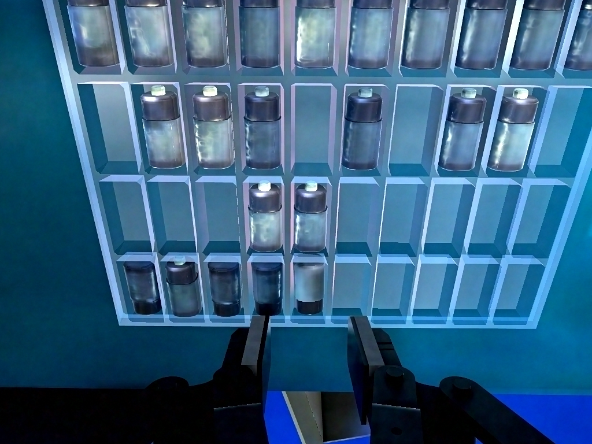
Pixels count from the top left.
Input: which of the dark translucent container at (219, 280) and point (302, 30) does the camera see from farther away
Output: It would be the dark translucent container at (219, 280).
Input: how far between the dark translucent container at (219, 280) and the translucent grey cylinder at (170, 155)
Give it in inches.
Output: About 2.1 inches, straight-line.
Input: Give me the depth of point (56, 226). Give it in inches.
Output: 7.2 inches or so.
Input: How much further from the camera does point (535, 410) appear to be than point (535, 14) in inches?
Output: Roughly 48.1 inches farther from the camera.
